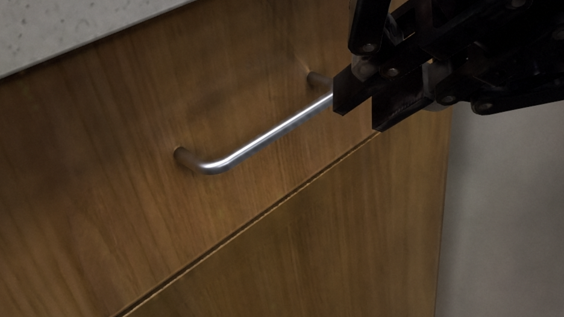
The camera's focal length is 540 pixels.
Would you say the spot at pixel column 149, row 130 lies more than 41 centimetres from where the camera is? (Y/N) N
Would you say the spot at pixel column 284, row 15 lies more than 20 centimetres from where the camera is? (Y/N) Y
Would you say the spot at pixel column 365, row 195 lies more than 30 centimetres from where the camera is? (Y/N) Y
